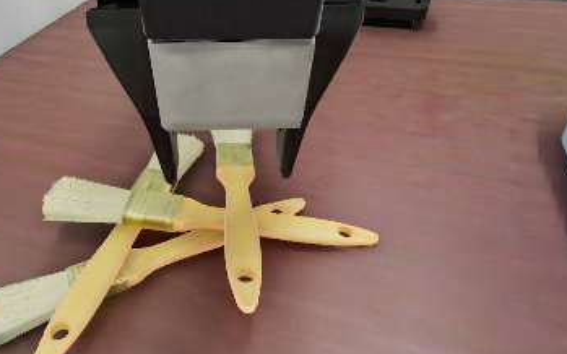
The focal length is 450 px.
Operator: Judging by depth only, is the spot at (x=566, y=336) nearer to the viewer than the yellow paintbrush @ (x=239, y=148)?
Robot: yes
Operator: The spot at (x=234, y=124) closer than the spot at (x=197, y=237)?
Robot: yes
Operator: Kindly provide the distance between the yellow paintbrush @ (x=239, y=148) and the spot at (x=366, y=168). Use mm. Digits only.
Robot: 78
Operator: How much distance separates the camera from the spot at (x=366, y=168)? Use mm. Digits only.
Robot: 279
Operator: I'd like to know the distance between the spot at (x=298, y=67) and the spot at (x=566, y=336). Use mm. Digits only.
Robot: 182
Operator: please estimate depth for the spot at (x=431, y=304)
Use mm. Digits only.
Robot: 206
